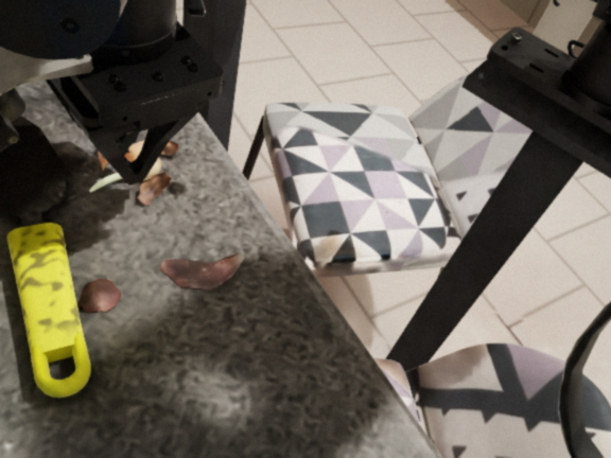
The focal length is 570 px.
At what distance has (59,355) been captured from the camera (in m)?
0.30

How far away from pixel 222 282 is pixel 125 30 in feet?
0.49

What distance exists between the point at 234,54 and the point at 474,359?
1.694ft

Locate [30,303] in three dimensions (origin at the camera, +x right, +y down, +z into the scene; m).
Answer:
(-0.139, 0.038, 0.300)

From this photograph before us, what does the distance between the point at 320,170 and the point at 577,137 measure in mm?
441

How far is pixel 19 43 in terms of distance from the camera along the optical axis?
18.9 cm

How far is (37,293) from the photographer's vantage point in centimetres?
30.4

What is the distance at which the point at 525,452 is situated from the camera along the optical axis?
560 millimetres

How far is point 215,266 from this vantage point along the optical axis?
0.35 meters

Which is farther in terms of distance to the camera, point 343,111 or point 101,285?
point 343,111

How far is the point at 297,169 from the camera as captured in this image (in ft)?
2.88

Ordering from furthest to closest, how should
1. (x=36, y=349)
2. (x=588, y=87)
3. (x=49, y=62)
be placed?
(x=588, y=87) → (x=36, y=349) → (x=49, y=62)

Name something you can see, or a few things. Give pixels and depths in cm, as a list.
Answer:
- brown peel (151, 187): 38.1 cm
- small peel scrap (102, 301): 32.2 cm

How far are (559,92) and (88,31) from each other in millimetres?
422

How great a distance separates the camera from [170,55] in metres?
0.29

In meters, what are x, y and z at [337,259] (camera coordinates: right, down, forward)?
(0.046, 0.042, 0.796)

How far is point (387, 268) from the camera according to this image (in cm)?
83.7

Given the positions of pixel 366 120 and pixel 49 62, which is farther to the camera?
pixel 366 120
